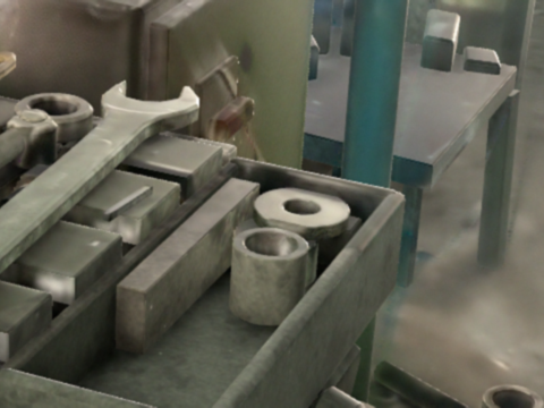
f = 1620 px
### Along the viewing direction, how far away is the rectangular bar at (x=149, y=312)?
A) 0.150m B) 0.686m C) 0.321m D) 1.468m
B) 0.686m

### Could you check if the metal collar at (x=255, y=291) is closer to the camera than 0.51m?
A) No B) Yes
A) No

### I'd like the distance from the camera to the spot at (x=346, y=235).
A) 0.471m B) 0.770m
B) 0.770m

